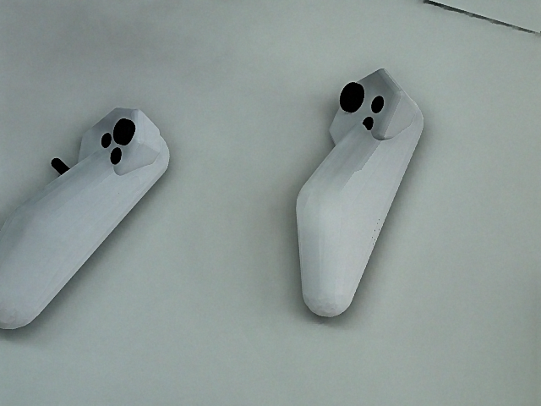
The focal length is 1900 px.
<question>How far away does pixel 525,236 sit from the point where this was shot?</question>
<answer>105.2 cm</answer>
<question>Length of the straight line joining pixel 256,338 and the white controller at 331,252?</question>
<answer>6.5 cm</answer>
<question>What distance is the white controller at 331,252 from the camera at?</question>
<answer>101.9 cm</answer>
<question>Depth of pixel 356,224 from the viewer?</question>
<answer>102.7 cm</answer>
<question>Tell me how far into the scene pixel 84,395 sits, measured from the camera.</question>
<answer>102.9 cm</answer>
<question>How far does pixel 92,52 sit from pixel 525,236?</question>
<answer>27.0 cm</answer>
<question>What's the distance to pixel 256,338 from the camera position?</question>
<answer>103.7 cm</answer>
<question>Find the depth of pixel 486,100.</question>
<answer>108.1 cm</answer>
